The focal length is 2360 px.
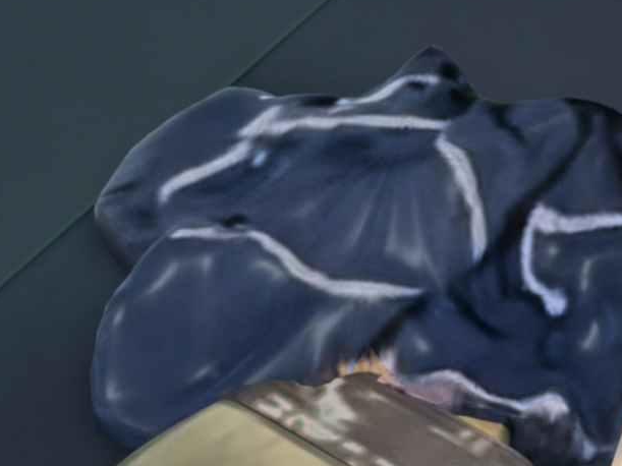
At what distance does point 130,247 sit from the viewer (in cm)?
63.1

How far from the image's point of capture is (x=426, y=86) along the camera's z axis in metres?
0.619

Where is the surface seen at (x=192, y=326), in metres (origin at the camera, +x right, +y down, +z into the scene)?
(-0.030, 0.024, 0.597)

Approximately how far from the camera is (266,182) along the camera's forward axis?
0.615 meters

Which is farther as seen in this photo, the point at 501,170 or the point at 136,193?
the point at 136,193

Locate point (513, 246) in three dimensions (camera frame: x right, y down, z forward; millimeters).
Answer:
(51, 3, 598)

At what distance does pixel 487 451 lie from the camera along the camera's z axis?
56.1 cm

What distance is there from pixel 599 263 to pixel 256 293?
3.41 inches

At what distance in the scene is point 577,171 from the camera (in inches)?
23.85

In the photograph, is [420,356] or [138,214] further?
[138,214]

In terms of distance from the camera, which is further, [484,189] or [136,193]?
[136,193]

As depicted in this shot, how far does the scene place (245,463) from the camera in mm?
557

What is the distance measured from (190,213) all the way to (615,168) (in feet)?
0.366

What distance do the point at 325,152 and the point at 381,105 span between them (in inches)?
0.79

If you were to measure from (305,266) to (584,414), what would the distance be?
0.259ft

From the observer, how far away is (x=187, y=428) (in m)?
0.568

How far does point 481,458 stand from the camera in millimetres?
559

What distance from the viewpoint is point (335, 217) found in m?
0.598

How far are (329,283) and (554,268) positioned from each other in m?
0.058

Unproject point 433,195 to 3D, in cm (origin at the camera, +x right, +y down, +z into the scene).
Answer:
(3.0, -0.9, 58.9)
